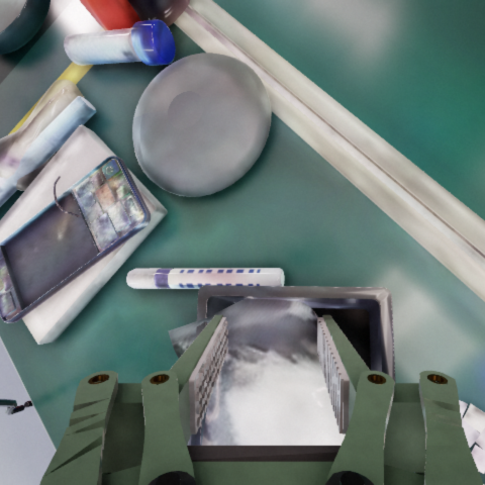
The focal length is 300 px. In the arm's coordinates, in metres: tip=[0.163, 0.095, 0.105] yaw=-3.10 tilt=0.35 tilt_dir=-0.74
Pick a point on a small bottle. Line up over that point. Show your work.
Small bottle: at (83, 44)
Where the gripper would land: (276, 331)
Gap right in the picture ≈ -0.196 m
Gap up in the picture ≈ 0.257 m
Picture right, in the arm's axes = (cos(yaw), sin(yaw)) = (cos(-3.10), sin(-3.10)) = (-0.999, -0.042)
Picture up, in the arm's axes = (-sin(yaw), cos(yaw)) = (0.042, -0.999)
Move = gap right × picture right + gap up × picture up = -0.196 × (-0.999, -0.042) + 0.257 × (0.042, -0.999) = (0.207, -0.249) m
New position = tip + move = (0.163, 0.095) + (0.207, -0.249) = (0.370, -0.154) m
Distance to move = √(0.207² + (-0.249)²) = 0.324 m
Lined up to begin with (within 0.02 m)? 0.324 ≥ 0.02, so no
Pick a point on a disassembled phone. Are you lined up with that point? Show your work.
Disassembled phone: at (27, 272)
Where the gripper would land: (276, 331)
Gap right in the picture ≈ -0.242 m
Gap up in the picture ≈ 0.041 m
Picture right, in the arm's axes = (cos(yaw), sin(yaw)) = (cos(-3.10), sin(-3.10)) = (-0.999, -0.042)
Picture up, in the arm's axes = (-sin(yaw), cos(yaw)) = (0.042, -0.999)
Move = gap right × picture right + gap up × picture up = -0.242 × (-0.999, -0.042) + 0.041 × (0.042, -0.999) = (0.243, -0.031) m
New position = tip + move = (0.163, 0.095) + (0.243, -0.031) = (0.406, 0.064) m
Distance to move = √(0.243² + (-0.031)²) = 0.245 m
Lined up (within 0.02 m)? 0.245 ≥ 0.02, so no
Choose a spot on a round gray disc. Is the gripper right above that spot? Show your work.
Round gray disc: at (209, 139)
Where the gripper would land: (276, 331)
Gap right in the picture ≈ -0.060 m
Gap up in the picture ≈ 0.143 m
Picture right, in the arm's axes = (cos(yaw), sin(yaw)) = (cos(-3.10), sin(-3.10)) = (-0.999, -0.042)
Picture up, in the arm's axes = (-sin(yaw), cos(yaw)) = (0.042, -0.999)
Move = gap right × picture right + gap up × picture up = -0.060 × (-0.999, -0.042) + 0.143 × (0.042, -0.999) = (0.066, -0.140) m
New position = tip + move = (0.163, 0.095) + (0.066, -0.140) = (0.229, -0.045) m
Distance to move = √(0.066² + (-0.140)²) = 0.155 m
Lined up (within 0.02 m)? 0.155 ≥ 0.02, so no
